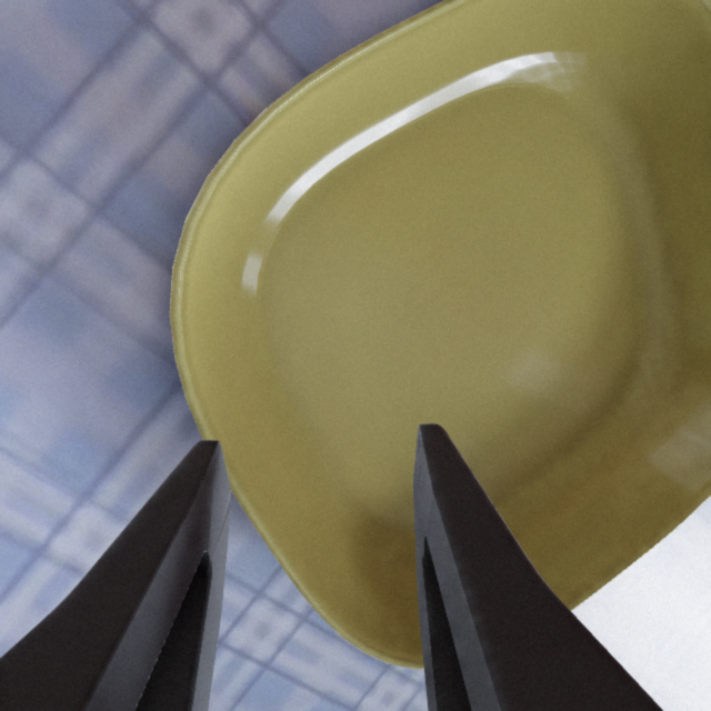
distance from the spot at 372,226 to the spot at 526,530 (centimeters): 9.8
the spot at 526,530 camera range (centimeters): 18.3
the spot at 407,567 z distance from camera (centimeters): 17.2
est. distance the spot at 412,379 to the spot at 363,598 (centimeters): 5.5
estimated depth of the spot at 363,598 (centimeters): 15.6
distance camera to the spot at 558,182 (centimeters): 16.4
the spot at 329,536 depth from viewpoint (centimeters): 15.7
